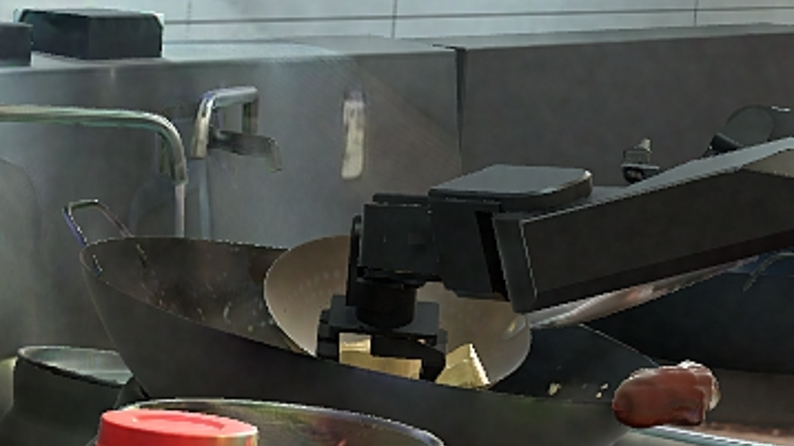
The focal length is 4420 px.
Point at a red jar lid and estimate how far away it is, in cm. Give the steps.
Location: (125, 431)
Opposite edges: (100, 428), (256, 445)
Apparent size = √((256 − 100)² + (445 − 428)²) = 157 px
Real size ≈ 11.7 cm
Distance from the camera = focal length × real size ÷ apparent size = 4420 × 11.7 ÷ 157 = 329.4 cm
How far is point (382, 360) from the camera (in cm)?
432.3
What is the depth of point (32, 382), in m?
4.757
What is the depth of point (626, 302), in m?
4.417
